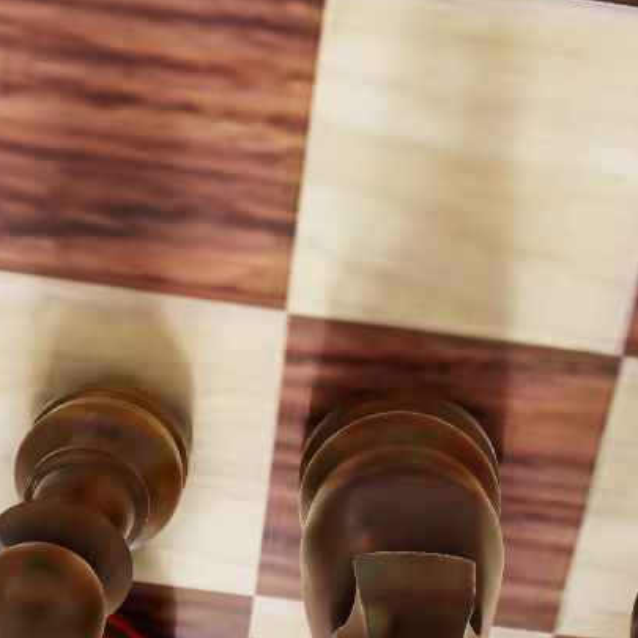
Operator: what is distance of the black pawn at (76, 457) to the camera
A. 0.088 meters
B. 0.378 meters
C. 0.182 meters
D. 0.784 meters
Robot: A
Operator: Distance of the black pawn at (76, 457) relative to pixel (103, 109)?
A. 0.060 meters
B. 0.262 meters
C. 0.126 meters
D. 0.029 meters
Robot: D
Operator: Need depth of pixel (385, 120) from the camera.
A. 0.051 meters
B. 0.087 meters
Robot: B
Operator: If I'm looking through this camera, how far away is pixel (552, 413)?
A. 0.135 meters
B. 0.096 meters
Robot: B
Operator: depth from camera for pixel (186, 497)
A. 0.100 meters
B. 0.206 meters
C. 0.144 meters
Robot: A
